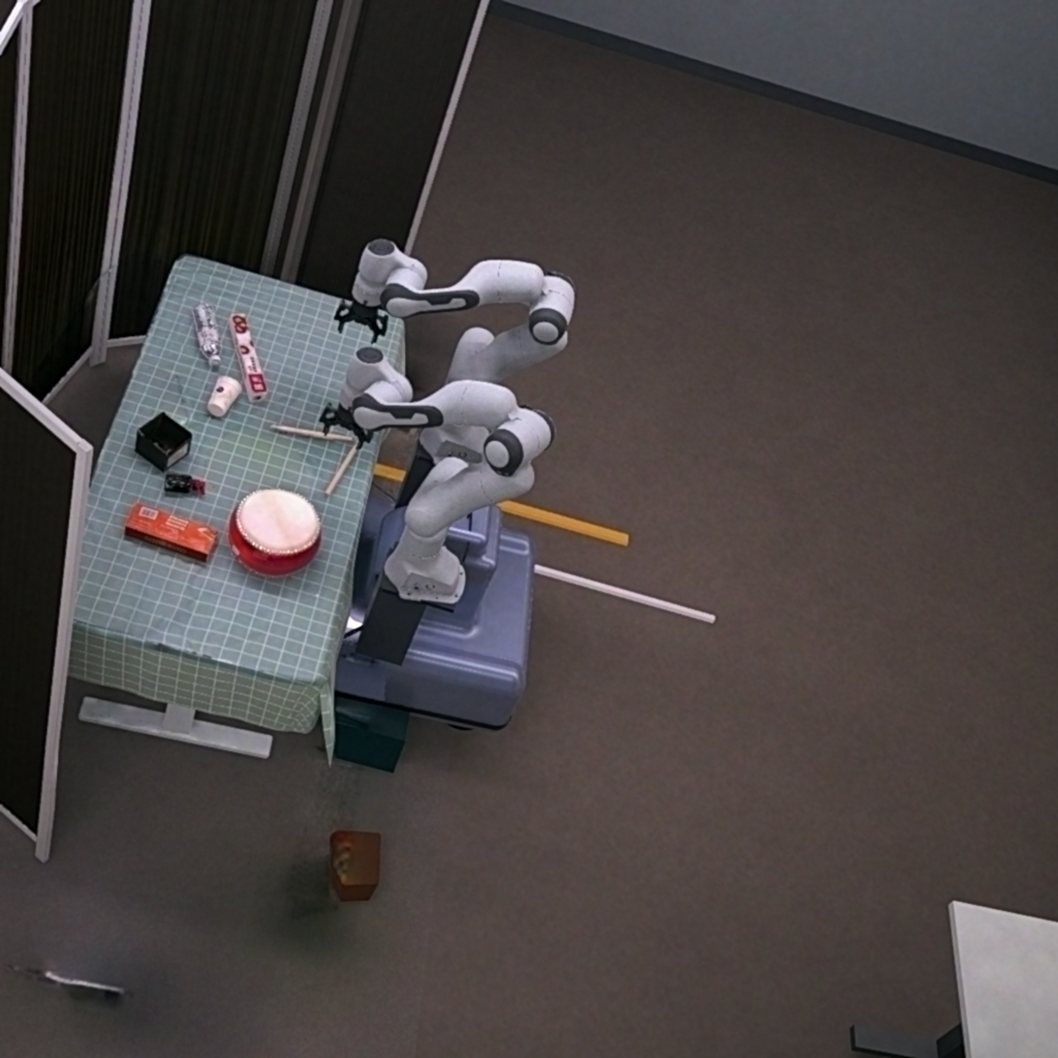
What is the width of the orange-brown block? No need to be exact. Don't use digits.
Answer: Fourteen centimetres
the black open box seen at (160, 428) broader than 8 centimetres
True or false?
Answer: True
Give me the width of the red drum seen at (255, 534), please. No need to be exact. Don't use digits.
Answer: Twenty-four centimetres
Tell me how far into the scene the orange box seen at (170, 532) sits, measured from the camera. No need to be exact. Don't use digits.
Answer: Four hundred six centimetres
